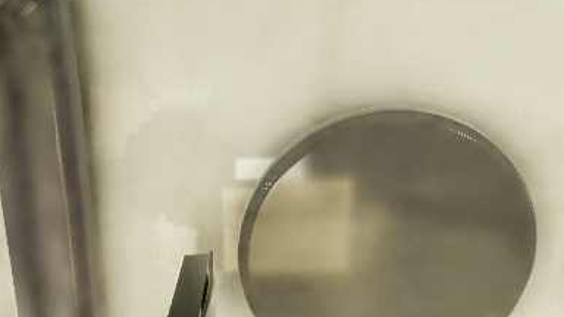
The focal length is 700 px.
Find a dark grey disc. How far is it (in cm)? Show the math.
Position in the image: (328, 257)
Opposite edges: (237, 243), (537, 243)
Span in the image = 537 - 237 = 300 px
True span: about 7.1 cm
Distance = focal length * true span / span in the image = 700 * 7.1 / 300 = 16.6 cm
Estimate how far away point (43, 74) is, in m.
0.145
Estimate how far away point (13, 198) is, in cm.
16.1
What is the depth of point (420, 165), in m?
0.157
